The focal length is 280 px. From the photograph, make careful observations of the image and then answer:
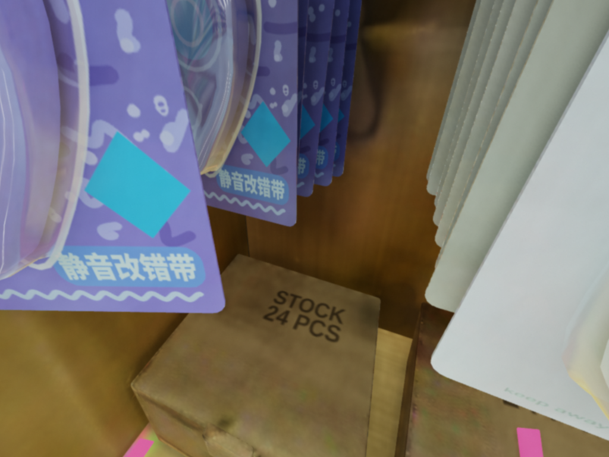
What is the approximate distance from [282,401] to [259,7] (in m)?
0.21

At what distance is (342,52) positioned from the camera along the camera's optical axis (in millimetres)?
131

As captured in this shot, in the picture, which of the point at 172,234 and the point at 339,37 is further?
the point at 339,37

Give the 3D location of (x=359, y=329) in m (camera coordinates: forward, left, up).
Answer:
(0.233, -0.043, -0.082)

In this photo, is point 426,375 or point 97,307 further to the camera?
point 426,375

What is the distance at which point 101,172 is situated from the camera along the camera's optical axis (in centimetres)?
5.7

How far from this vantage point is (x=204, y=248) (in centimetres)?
6.9

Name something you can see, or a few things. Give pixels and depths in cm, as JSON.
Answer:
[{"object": "brown cardboard box", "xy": [255, 397], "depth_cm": 18.3}]

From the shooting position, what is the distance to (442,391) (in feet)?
0.62

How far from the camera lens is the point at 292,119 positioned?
4.04 inches

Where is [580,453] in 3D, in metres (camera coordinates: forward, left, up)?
(0.172, -0.155, -0.128)

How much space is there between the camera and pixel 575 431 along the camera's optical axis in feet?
0.59

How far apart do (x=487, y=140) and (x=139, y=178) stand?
3.19 inches

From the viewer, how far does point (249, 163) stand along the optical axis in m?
0.12

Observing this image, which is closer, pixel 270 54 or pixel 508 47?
pixel 508 47

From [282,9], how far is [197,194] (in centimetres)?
6.8

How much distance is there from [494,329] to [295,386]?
16.9 cm

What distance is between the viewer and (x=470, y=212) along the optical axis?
2.48 inches
